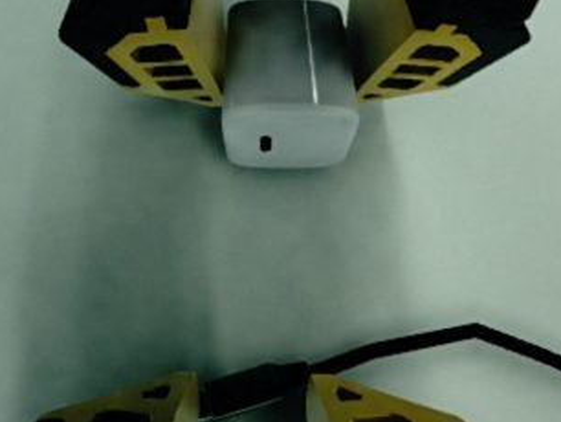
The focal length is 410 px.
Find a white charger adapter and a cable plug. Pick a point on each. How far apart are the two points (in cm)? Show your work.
White charger adapter: pixel (292, 41), depth ≈ 10.4 cm
Cable plug: pixel (263, 386), depth ≈ 10.0 cm
Offset across the image ≈ 9.1 cm
Depth offset = 10.4 - 10.0 = 0.4 cm
Total distance = sqrt(offset across the image^2 + depth offset^2) = sqrt(9.1^2 + 0.4^2) = 9.1 cm
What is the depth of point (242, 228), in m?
0.123
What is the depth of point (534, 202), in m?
0.123
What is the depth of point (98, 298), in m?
0.116
